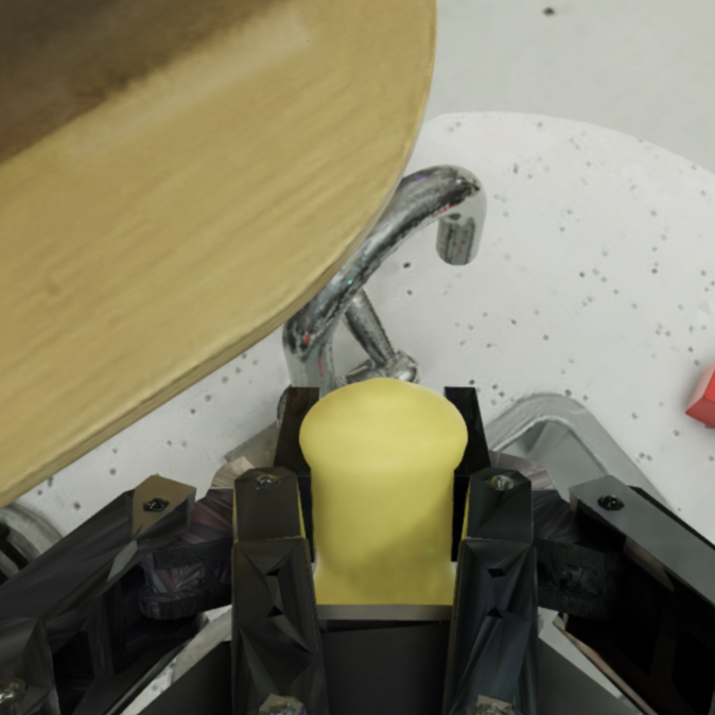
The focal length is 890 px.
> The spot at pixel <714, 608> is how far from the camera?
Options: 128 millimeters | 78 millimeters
128 millimeters
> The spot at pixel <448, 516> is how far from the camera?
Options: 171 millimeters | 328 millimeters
171 millimeters
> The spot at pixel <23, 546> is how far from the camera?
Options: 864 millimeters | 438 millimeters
438 millimeters
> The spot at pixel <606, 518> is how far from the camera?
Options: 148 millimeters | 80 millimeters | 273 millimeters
148 millimeters
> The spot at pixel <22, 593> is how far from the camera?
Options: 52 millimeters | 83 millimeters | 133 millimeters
133 millimeters
